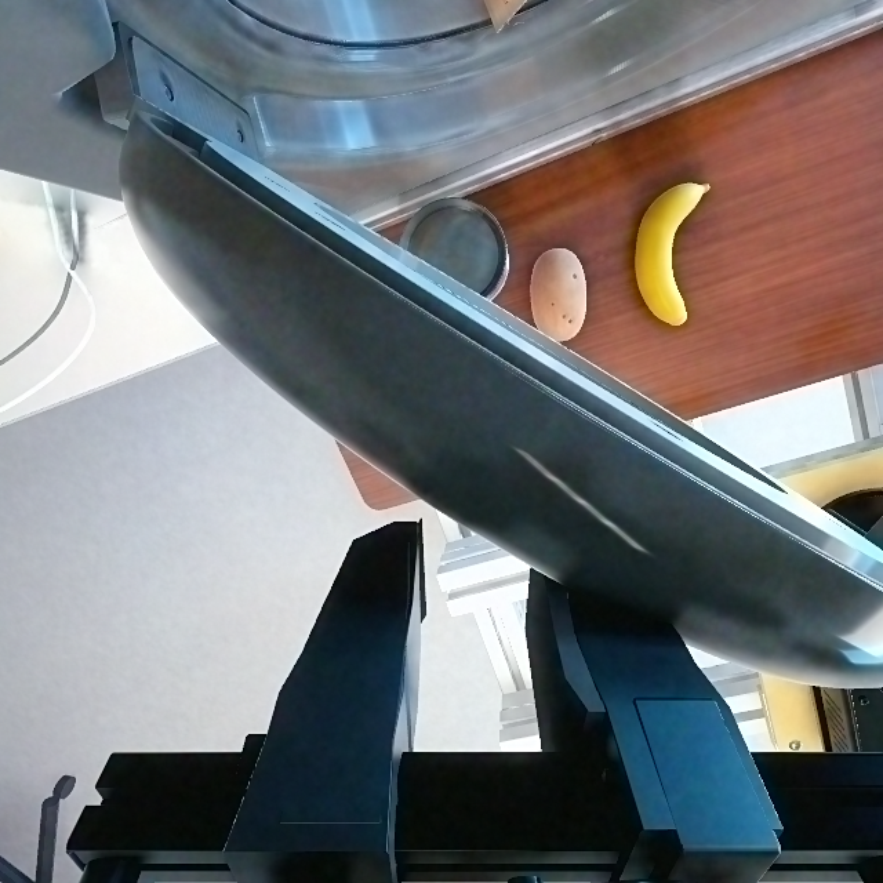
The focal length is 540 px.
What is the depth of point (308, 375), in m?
0.074
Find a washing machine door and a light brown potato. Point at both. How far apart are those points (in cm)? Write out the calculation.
Washing machine door: pixel (295, 282), depth ≈ 7.0 cm
Light brown potato: pixel (551, 308), depth ≈ 35.4 cm
Gap across the image ≈ 11.2 cm
Depth gap = 35.4 − 7.0 = 28.4 cm
Total distance = √(gap across the image² + depth gap²) = √(11.2² + 28.4²) = 30.5 cm
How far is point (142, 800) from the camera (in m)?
0.067
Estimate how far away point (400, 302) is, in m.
0.065
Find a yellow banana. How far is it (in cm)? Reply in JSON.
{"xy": [658, 276], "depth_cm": 35.2}
